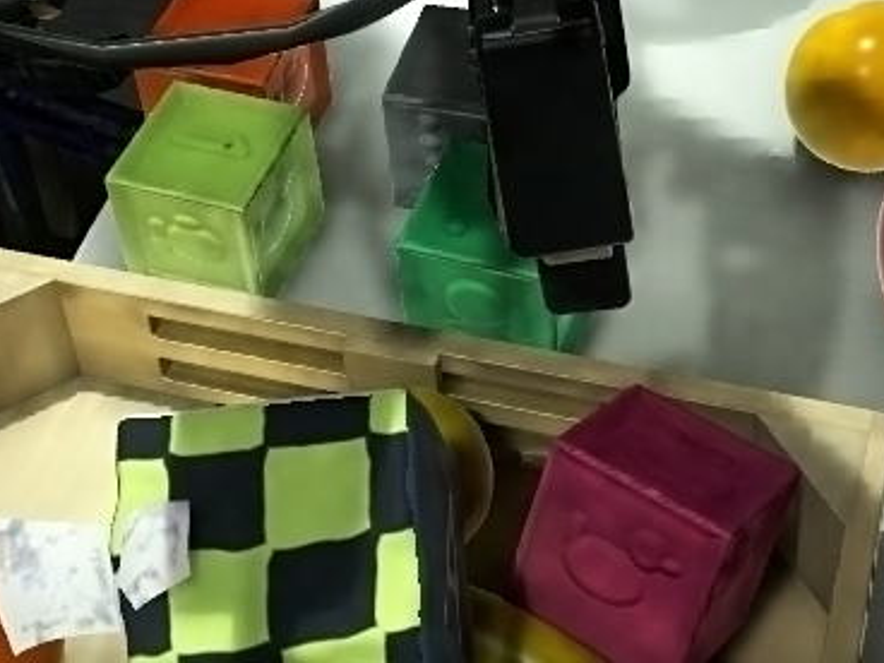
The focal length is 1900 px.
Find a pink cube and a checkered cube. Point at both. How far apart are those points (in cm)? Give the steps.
Pink cube: at (676, 546), depth ≈ 50.3 cm
Checkered cube: at (311, 484), depth ≈ 46.3 cm
Offset across the image ≈ 9.9 cm
Depth offset = 50.3 - 46.3 = 4.0 cm
Total distance = √(offset across the image² + depth offset²) = √(9.9² + 4.0²) = 10.7 cm
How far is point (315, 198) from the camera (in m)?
0.691
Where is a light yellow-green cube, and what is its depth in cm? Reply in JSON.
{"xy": [241, 227], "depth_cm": 63.6}
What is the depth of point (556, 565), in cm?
52.3
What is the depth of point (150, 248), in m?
0.670
